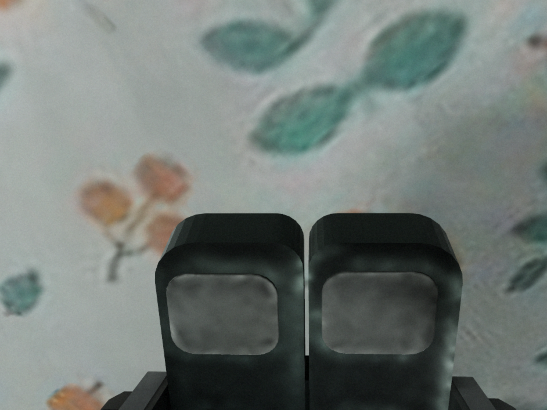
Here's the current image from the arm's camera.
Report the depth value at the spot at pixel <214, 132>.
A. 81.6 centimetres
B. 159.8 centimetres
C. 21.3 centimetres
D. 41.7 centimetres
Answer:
C
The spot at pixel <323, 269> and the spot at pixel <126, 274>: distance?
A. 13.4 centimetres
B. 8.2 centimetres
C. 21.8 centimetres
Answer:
A
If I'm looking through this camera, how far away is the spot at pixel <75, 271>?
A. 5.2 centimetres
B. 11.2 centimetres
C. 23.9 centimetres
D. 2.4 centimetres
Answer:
C
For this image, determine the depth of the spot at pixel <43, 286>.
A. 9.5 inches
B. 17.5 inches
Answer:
A
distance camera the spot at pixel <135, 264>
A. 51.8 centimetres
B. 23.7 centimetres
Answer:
B
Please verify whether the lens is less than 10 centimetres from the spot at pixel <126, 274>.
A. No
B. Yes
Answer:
A
